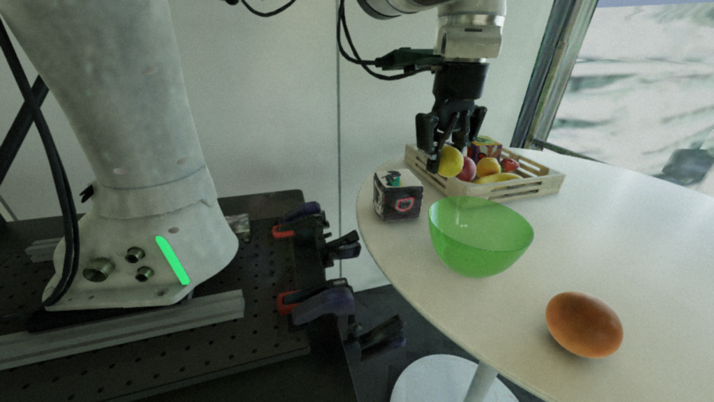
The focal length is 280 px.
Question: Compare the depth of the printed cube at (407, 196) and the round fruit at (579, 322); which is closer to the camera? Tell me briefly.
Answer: Closer: the round fruit

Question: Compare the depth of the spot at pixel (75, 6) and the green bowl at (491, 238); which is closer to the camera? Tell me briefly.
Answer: Closer: the spot at pixel (75, 6)

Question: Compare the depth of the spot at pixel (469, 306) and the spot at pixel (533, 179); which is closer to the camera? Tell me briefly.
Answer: Closer: the spot at pixel (469, 306)

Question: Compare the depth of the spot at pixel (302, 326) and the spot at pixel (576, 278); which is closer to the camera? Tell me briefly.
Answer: Closer: the spot at pixel (302, 326)

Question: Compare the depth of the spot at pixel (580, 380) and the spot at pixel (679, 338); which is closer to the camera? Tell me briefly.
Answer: Closer: the spot at pixel (580, 380)

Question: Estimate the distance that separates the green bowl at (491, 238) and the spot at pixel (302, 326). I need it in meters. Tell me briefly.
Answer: 0.345 m or so.

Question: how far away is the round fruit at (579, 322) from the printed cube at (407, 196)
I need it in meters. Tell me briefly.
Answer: Around 0.313 m.

